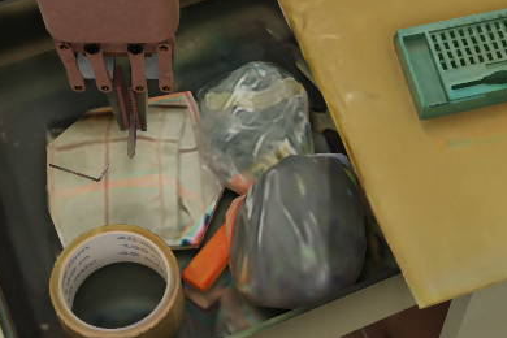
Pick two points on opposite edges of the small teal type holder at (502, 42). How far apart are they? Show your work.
Physical span: about 7.1 cm
Edge pixels: (475, 14), (494, 105)
Span in pixels = sqrt((494 - 475)^2 + (105 - 14)^2) = 93 px
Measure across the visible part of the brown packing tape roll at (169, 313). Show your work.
Physical span: about 9.0 cm
Edge pixels: (57, 314), (179, 273)
Span in pixels = sqrt((179 - 57)^2 + (314 - 273)^2) = 129 px
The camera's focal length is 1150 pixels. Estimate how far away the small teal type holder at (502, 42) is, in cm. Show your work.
Depth = focal length * physical span / span in pixels = 1150 * 7.1 / 93 = 87.8 cm
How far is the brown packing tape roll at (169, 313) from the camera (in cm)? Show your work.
Depth = focal length * physical span / span in pixels = 1150 * 9.0 / 129 = 80.2 cm
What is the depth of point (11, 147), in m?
0.93
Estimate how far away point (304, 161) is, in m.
0.87
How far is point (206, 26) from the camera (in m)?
1.00
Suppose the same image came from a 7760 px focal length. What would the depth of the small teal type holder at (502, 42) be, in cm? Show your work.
Depth = focal length * physical span / span in pixels = 7760 * 7.1 / 93 = 592.4 cm
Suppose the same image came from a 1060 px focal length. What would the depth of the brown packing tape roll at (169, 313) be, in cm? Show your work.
Depth = focal length * physical span / span in pixels = 1060 * 9.0 / 129 = 74.0 cm
